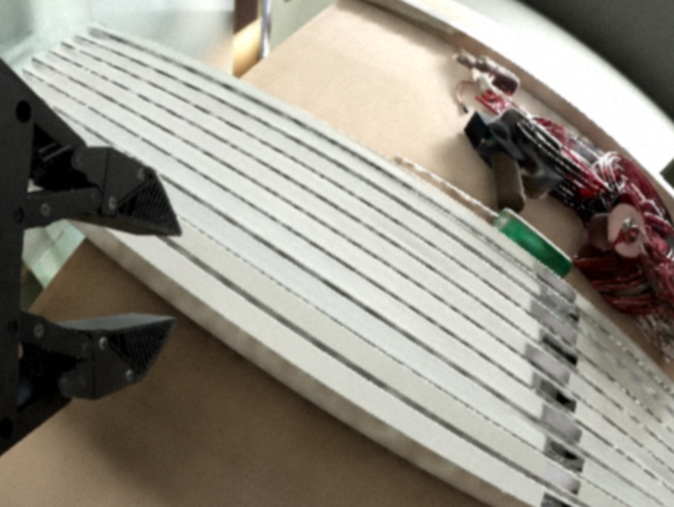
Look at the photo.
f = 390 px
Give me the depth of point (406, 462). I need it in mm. About 272 mm
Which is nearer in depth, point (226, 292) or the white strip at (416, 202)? Point (226, 292)
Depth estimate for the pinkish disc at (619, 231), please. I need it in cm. About 40.0 cm
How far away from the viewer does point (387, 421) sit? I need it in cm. About 24.0 cm
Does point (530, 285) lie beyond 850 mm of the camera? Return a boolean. False
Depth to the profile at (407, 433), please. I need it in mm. About 240 mm
